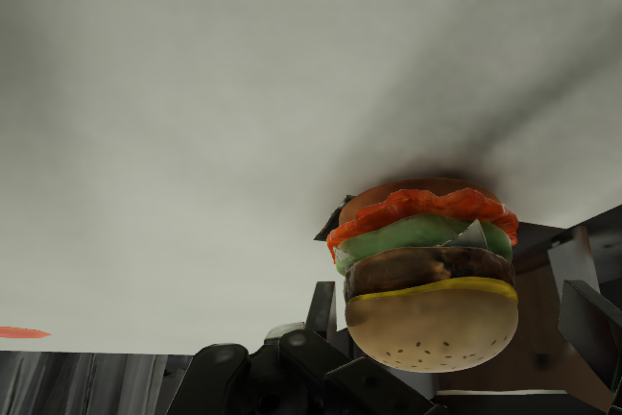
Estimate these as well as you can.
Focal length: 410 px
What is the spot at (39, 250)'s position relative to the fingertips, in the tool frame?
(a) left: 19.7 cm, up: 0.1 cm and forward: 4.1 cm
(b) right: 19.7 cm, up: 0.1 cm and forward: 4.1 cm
(a) left: 19.7 cm, up: 0.1 cm and forward: 4.1 cm
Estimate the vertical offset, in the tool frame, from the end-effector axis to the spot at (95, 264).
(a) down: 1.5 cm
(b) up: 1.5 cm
(a) down: 1.5 cm
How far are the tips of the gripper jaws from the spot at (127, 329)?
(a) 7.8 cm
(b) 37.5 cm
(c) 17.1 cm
(b) 37.5 cm
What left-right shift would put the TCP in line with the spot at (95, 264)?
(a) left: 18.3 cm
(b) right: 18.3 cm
(a) left: 18.3 cm
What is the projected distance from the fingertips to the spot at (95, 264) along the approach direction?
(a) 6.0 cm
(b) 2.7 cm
(a) 6.0 cm
